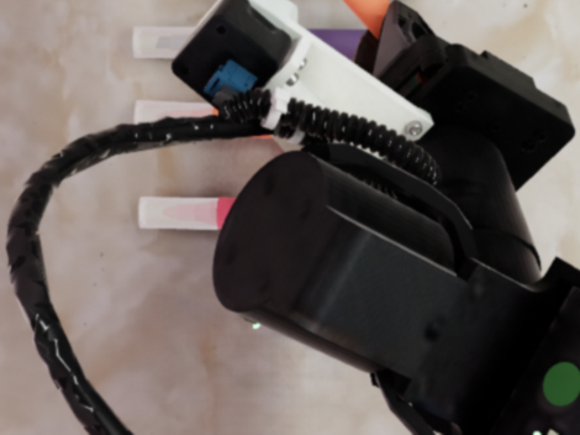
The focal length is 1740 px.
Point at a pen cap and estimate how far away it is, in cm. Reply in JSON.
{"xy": [198, 206], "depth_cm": 82.0}
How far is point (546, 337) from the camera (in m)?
0.563
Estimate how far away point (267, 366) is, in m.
0.837
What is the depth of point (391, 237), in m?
0.568
